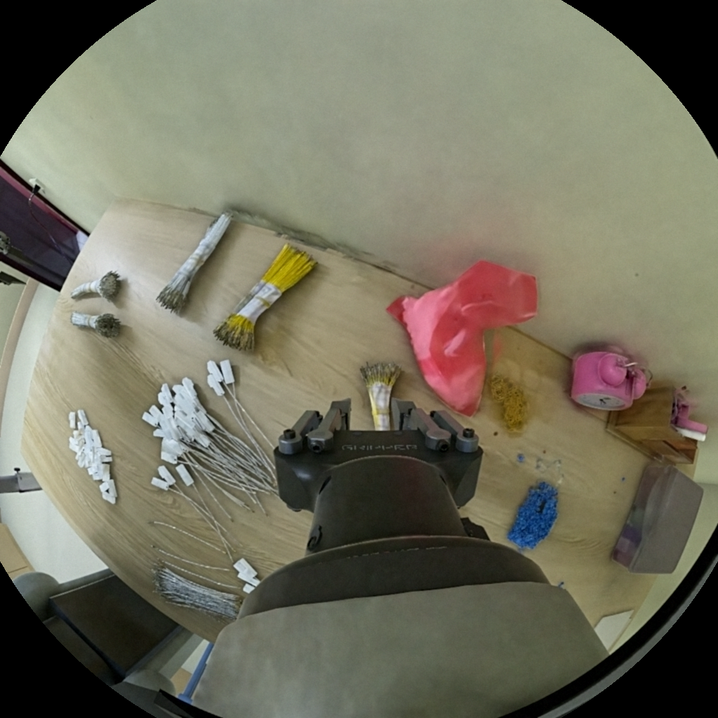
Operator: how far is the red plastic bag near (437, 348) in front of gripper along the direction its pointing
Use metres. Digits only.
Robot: 0.027
